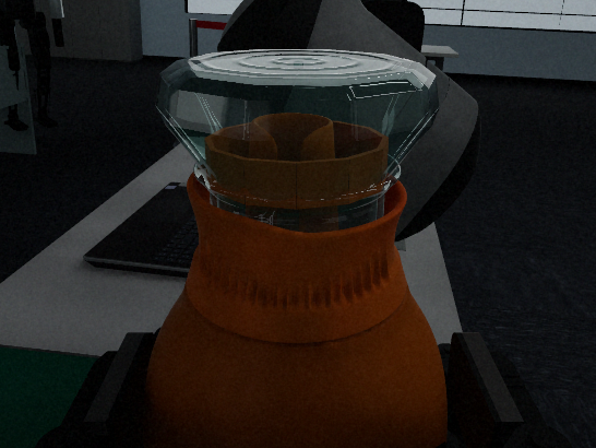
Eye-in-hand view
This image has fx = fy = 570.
- Figure out the depth difference between the spot at (x=187, y=174) and the closer spot at (x=287, y=310)
Measure in cm. Reply in plain English.
- Taking the spot at (x=287, y=310) as the reference, the spot at (x=187, y=174) is farther away by 117.1 centimetres.
- please estimate depth for the spot at (x=185, y=177)
Measure in cm. Reply in plain English.
- The depth at the spot at (x=185, y=177) is 126.8 centimetres.
- Depth of the spot at (x=262, y=435) from the viewer? Measure in cm. Reply in plain English.
- The spot at (x=262, y=435) lies at roughly 12.5 centimetres from the camera.
